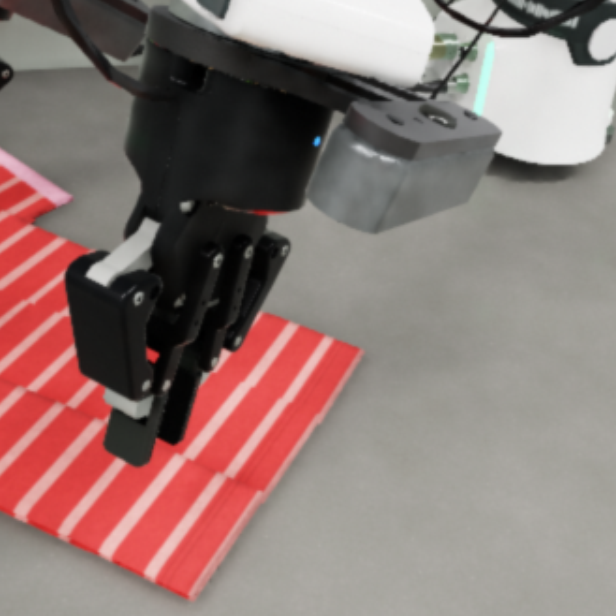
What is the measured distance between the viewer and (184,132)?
1.109ft

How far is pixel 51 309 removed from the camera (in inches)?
24.02

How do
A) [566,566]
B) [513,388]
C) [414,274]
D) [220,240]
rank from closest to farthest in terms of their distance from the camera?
[220,240]
[566,566]
[513,388]
[414,274]

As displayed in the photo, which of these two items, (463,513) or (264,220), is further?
(463,513)

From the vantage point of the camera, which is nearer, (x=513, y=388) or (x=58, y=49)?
(x=513, y=388)

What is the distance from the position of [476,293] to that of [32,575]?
1.248 feet

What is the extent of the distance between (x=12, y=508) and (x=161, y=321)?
172mm

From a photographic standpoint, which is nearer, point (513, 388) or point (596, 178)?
point (513, 388)

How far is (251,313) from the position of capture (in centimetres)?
43.5

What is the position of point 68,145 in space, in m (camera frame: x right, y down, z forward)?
(-0.194, -0.131, 0.777)

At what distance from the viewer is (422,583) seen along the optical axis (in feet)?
1.597

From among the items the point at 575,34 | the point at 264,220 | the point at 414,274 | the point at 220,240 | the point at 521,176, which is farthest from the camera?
the point at 521,176

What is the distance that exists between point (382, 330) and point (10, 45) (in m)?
0.446

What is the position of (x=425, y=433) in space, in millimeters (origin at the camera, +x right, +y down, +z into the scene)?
(73, 78, 574)

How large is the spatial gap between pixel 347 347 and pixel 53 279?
0.202 m

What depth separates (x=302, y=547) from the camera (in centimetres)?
49.5

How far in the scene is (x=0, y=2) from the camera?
465 mm

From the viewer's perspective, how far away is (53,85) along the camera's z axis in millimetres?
851

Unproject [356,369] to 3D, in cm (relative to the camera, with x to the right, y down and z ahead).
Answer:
(3.2, 4.1, 61.2)

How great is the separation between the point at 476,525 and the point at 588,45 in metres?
0.428

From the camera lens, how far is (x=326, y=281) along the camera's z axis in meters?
0.681

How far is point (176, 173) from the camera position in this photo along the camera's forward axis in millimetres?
343

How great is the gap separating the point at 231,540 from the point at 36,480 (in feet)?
0.357
